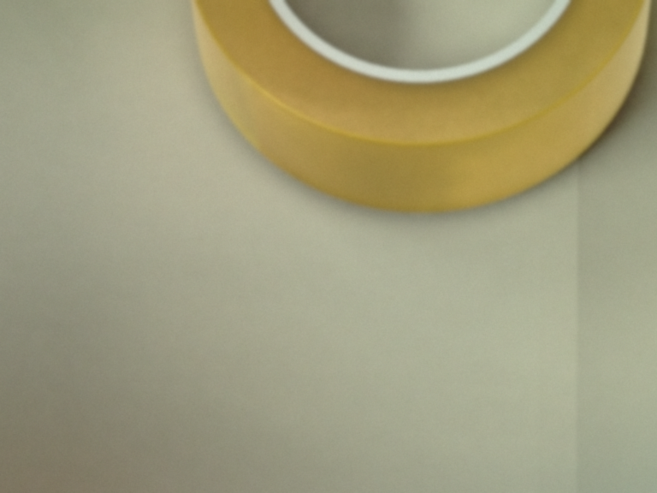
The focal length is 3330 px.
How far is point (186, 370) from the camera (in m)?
0.790
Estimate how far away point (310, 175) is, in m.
0.800
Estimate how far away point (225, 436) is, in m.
0.784
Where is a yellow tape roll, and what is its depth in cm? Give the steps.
Position in the image: (342, 122)
Edge pixels: (222, 106), (619, 106)
Apparent size = 619 - 222 = 397 px
Physical size ≈ 9.5 cm
Distance = focal length * physical size / apparent size = 3330 * 9.5 / 397 = 79.7 cm
